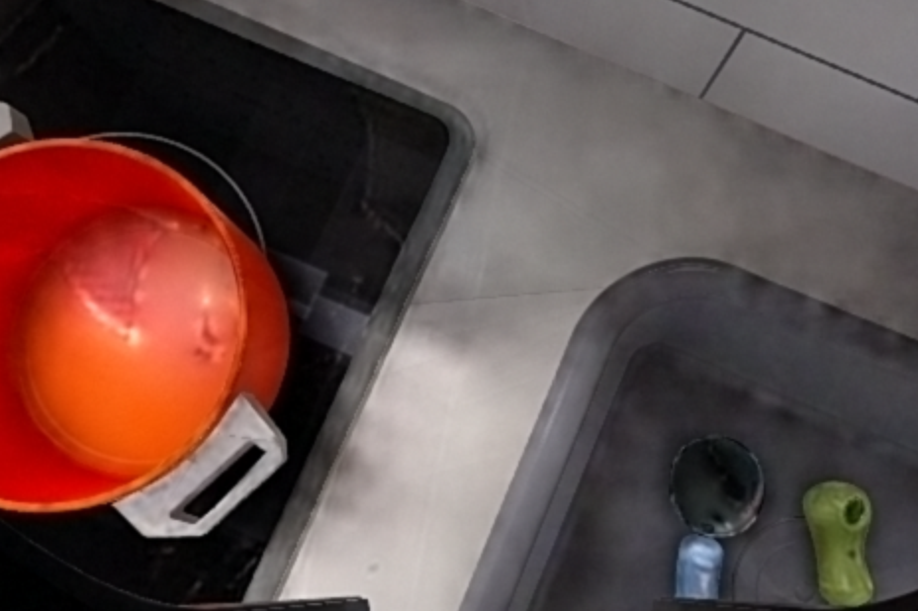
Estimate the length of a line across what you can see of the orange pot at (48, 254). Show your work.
Real size ≈ 8.3 cm
Opposite edges: (73, 509), (85, 138)
Size in the image = √((85 - 73)² + (509 - 138)²) = 371 px
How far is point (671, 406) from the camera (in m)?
0.247
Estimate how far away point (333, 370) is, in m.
0.180
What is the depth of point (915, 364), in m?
0.184
